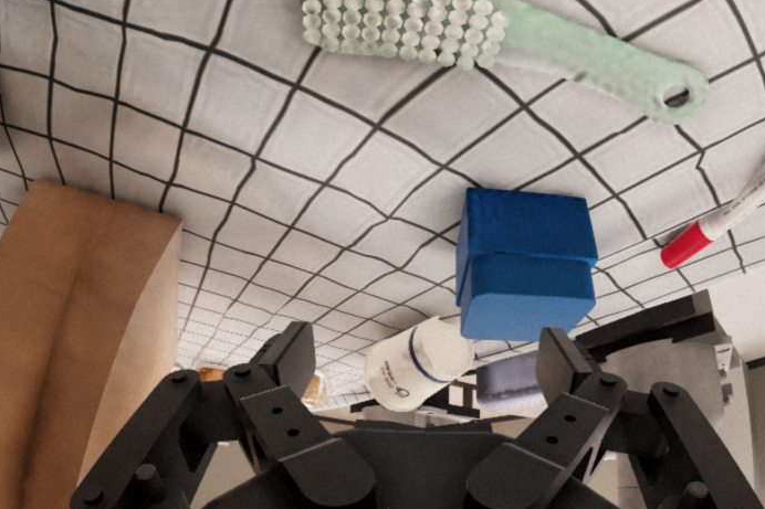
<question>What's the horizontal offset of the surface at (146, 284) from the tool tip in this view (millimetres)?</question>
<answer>Left: 158 mm</answer>
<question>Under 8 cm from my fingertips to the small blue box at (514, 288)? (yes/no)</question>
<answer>Yes</answer>
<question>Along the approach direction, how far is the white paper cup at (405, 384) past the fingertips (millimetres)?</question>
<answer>152 mm</answer>
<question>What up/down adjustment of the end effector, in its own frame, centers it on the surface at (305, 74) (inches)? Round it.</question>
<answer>Up: 4 in</answer>
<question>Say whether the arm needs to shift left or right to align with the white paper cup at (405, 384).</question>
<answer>Left</answer>
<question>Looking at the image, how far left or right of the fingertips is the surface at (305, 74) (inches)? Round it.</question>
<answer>Left: 2 in</answer>
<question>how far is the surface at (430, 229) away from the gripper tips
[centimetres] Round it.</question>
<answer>9 cm</answer>
